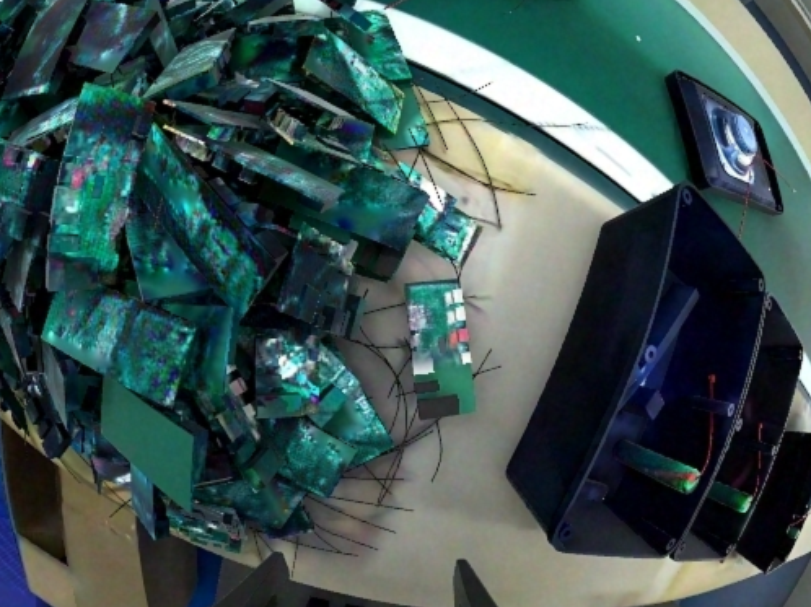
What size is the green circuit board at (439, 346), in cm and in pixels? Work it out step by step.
Actual size ≈ 7.6 cm
Edges: (432, 281), (447, 416)
Apparent size = sqrt((447 - 432)^2 + (416 - 281)^2) = 136 px
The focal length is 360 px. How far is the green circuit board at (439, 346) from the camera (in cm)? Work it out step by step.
Distance from the camera = focal length * actual size / apparent size = 360 * 7.6 / 136 = 20.1 cm
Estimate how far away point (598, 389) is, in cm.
18.0
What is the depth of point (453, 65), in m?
0.225
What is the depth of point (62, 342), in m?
0.105
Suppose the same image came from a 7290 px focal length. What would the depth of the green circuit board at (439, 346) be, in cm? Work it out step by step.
Distance from the camera = focal length * actual size / apparent size = 7290 * 7.6 / 136 = 407.4 cm
